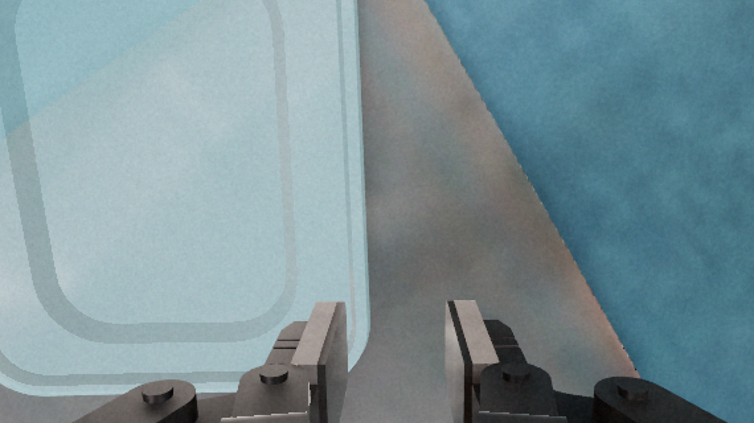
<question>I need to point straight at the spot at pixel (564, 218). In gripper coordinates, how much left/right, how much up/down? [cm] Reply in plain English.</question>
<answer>Aligning the claw with the spot at pixel (564, 218) in the end effector's frame takes 5.0 centimetres to the right and 2.1 centimetres up.</answer>
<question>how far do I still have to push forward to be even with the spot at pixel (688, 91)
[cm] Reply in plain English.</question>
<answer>In the pointing direction, the distance still to close between the jaws and the spot at pixel (688, 91) is 5.0 centimetres.</answer>
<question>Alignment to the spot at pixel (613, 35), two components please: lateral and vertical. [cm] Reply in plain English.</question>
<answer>In the plane at right angles to the fingers, the tool must move to align with the spot at pixel (613, 35) by 6.0 centimetres to the right and 7.4 centimetres up.</answer>
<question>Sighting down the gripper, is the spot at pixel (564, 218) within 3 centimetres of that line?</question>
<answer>No.</answer>
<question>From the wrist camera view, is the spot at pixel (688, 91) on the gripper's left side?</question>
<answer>No.</answer>
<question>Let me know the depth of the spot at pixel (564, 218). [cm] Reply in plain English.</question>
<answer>The spot at pixel (564, 218) lies at roughly 19.2 centimetres from the camera.</answer>
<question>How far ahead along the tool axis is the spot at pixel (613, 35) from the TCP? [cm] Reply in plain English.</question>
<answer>The spot at pixel (613, 35) lies ahead of the gripper tips, along the gripper axis, by 4.9 centimetres.</answer>
